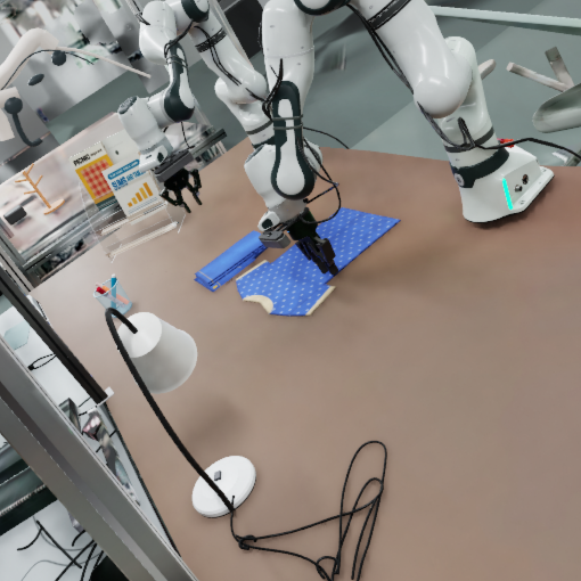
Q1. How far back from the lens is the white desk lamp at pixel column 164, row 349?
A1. 1.19m.

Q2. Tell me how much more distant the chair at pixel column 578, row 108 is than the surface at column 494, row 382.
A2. 1.24m.

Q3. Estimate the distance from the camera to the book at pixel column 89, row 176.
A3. 2.61m.

